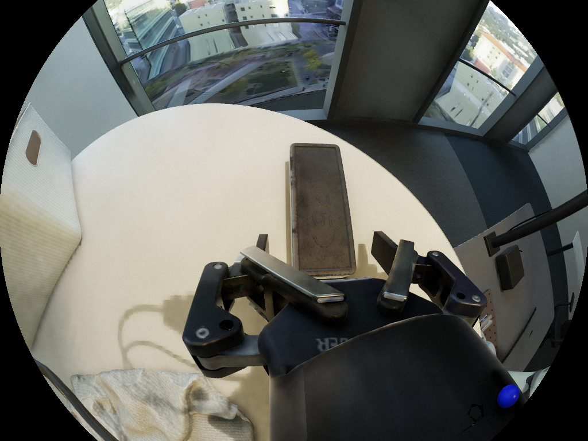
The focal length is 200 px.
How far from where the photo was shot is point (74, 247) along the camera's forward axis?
0.159 metres

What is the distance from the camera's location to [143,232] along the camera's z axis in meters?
0.180

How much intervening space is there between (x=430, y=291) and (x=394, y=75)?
5.837ft

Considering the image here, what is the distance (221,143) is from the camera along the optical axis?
0.726 feet

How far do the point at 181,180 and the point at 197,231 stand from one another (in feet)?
0.224

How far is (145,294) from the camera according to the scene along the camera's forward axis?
158mm

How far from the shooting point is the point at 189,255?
0.575ft

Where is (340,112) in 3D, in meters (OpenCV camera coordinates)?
(0.408, -0.956, 1.591)

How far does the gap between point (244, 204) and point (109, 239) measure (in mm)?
179

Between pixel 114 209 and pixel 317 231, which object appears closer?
pixel 317 231

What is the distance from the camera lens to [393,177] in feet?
0.705

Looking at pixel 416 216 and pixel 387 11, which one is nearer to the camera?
pixel 416 216

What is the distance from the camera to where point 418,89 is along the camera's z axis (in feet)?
4.334

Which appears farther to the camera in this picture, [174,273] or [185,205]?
[185,205]

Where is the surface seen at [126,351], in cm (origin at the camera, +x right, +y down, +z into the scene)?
(-18.1, 14.1, 13.3)

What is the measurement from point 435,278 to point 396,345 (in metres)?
0.111

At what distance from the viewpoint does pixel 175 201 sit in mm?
194
